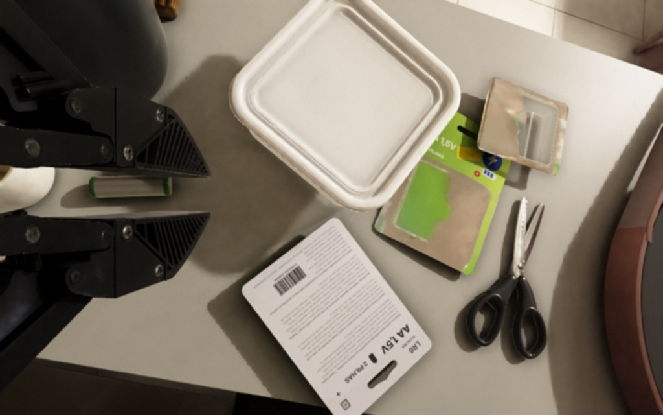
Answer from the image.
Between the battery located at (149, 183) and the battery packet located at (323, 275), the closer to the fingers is the battery.
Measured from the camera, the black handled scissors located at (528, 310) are 0.31 metres away.
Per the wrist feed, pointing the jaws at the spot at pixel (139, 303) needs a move down.
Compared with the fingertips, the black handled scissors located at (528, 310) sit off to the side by 0.21 metres to the right.
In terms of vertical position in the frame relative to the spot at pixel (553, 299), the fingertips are further up.
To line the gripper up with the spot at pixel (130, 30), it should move 0.04 metres to the left and 0.09 metres up.
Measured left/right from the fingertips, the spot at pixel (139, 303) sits 0.06 metres to the left.
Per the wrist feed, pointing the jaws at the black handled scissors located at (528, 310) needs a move down.
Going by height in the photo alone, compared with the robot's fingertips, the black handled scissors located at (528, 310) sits lower.
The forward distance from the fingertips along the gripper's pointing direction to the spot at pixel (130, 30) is 0.02 metres.
